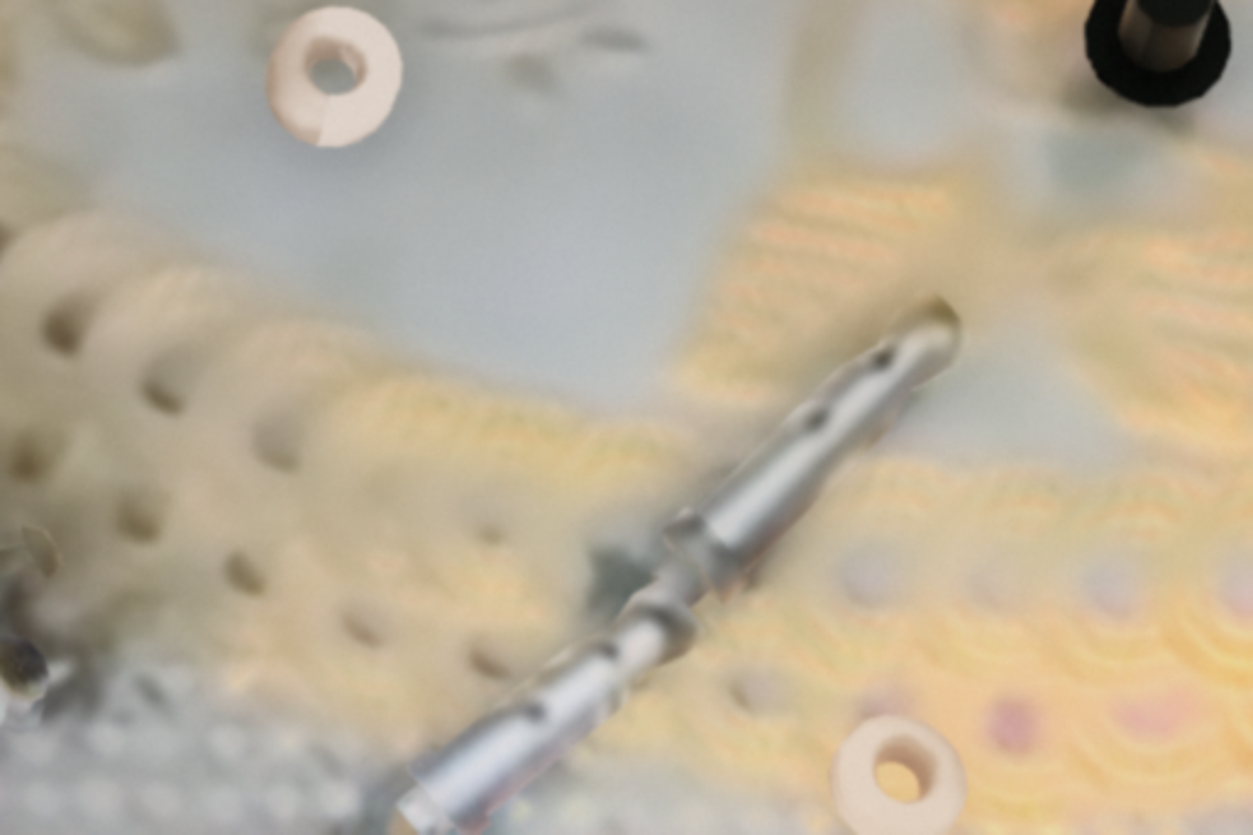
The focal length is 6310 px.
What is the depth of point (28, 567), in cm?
58.1
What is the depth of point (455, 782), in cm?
56.9
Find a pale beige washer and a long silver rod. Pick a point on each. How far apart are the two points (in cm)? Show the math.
Pale beige washer: at (284, 89), depth ≈ 59.6 cm
Long silver rod: at (826, 443), depth ≈ 58.1 cm
Difference across the image ≈ 6.0 cm
Depth difference = 59.6 − 58.1 = 1.5 cm
Distance = √(difference across the image² + depth difference²) = √(6.0² + 1.5²) = 6.2 cm
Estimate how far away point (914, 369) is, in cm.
58.5
